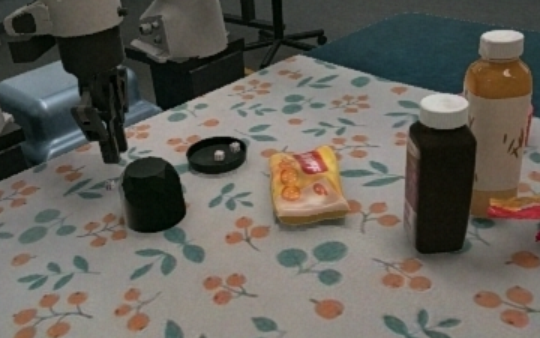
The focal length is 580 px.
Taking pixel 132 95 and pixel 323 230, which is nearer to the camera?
pixel 323 230

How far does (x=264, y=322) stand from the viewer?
1.747ft

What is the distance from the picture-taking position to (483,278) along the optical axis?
56.8 cm

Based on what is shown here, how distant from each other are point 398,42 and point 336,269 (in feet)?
2.227

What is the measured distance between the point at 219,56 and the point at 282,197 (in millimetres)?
568

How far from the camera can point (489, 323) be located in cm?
51.9

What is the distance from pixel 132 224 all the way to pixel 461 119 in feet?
1.205

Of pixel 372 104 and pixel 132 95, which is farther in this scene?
pixel 132 95

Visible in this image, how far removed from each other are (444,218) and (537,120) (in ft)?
1.129

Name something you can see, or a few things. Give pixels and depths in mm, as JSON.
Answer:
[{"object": "black container", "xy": [155, 211], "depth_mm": 648}, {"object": "yellow snack packet", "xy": [317, 172], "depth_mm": 701}, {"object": "dark bottle", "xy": [434, 194], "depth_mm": 559}]

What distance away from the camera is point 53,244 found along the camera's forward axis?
65.3cm

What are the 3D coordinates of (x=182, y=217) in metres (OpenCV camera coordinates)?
(-0.104, 0.057, 0.679)

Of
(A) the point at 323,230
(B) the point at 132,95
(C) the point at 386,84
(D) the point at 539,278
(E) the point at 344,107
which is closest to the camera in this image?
(D) the point at 539,278

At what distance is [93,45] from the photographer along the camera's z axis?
2.055ft

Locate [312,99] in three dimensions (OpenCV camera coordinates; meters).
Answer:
(0.067, -0.111, 0.949)

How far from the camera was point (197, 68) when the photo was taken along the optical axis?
1127 mm

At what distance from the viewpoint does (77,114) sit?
0.636 metres

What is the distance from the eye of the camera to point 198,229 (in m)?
0.662
